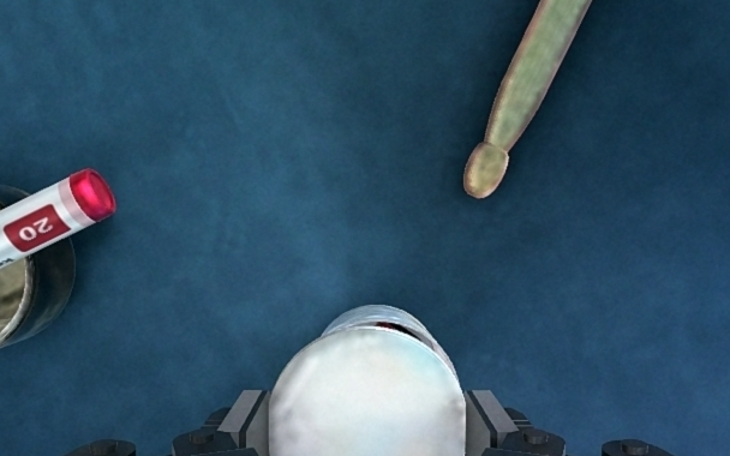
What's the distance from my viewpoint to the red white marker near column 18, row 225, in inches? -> 7.8 in
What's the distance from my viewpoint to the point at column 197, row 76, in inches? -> 9.9 in
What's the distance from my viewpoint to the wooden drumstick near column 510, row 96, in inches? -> 9.3 in
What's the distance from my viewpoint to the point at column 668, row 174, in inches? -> 9.9 in
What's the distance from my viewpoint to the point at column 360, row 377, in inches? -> 6.9 in
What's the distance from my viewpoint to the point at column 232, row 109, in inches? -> 9.9 in
